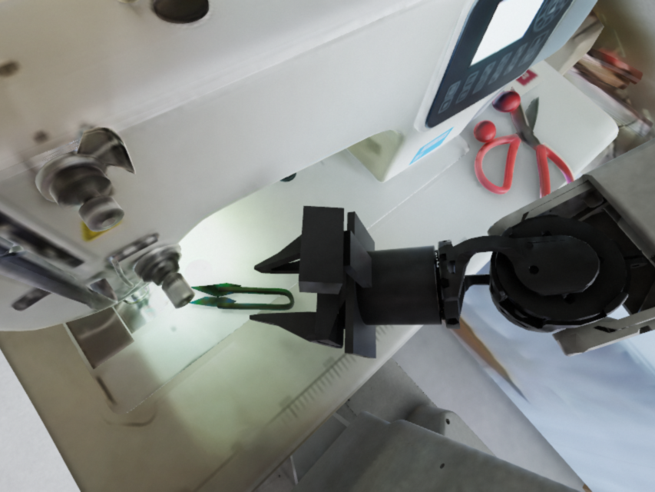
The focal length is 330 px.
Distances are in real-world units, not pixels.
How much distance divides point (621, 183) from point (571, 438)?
0.979 meters

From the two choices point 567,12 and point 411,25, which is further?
point 567,12

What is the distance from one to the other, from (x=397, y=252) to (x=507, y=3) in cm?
17.0

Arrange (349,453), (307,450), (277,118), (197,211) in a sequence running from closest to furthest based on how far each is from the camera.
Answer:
(277,118) → (197,211) → (349,453) → (307,450)

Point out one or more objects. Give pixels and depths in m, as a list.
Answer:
- red handled scissors [526,121]: 0.447 m
- dark green thread snips [227,301]: 0.304 m
- red ball [506,105]: 0.438 m

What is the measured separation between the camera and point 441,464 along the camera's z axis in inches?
9.11

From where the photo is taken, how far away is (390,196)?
0.378 m

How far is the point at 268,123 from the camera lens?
15.7 cm

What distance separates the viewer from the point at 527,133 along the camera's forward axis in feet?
1.445

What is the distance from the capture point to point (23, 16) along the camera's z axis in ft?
0.383

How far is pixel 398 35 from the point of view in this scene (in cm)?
17.1

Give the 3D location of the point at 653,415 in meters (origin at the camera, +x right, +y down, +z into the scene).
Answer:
(0.627, 0.326, 0.643)

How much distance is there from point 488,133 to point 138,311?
440 millimetres

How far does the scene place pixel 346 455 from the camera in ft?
1.218

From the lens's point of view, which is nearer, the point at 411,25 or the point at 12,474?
the point at 411,25

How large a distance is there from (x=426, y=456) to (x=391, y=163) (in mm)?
258

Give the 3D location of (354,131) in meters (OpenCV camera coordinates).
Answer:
(0.017, -0.077, 0.219)

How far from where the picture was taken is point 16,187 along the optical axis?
101 millimetres
